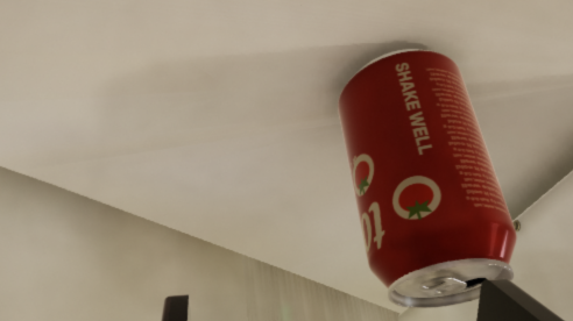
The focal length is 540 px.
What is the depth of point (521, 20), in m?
0.27
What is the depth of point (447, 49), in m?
0.28
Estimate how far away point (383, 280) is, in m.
0.26
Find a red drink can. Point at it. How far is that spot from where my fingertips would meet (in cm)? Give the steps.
Where the fingertips would meet: at (324, 297), depth ≈ 17.3 cm
Red drink can: at (428, 172), depth ≈ 23.9 cm
Forward = object depth - fingertip depth = 23.9 - 17.3 = 6.6 cm
Right of the fingertips ≈ 5.9 cm
Down from the fingertips ≈ -4.7 cm
Distance = √(forward² + right² + down²) = √(6.6² + 5.9² + (-4.7)²) = 10.0 cm
